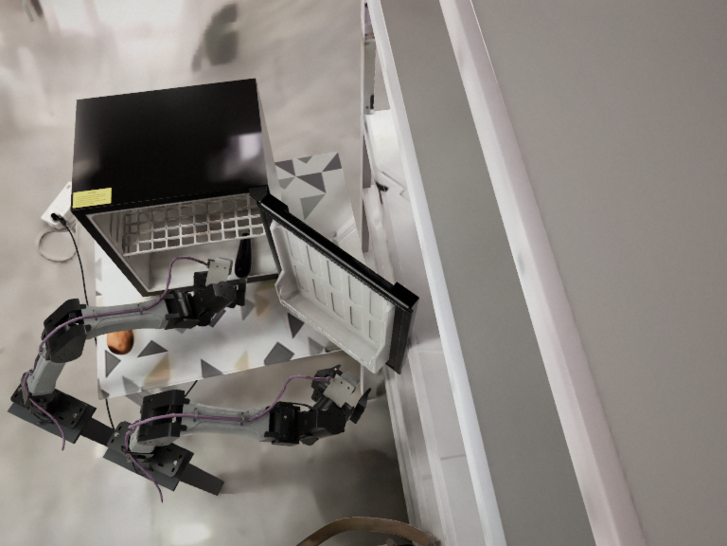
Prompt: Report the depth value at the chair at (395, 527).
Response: Around 1.5 m.

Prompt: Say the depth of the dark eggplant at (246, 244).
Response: Around 1.7 m.

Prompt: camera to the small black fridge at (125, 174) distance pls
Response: Around 1.3 m.

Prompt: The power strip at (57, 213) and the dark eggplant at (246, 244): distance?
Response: Around 1.5 m.

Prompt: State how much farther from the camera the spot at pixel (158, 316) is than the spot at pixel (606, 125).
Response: Around 0.8 m.

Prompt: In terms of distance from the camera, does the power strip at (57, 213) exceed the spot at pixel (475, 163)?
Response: Yes.

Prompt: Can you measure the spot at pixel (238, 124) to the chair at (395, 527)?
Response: Around 1.1 m.

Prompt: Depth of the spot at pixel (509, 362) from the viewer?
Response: Around 0.9 m.

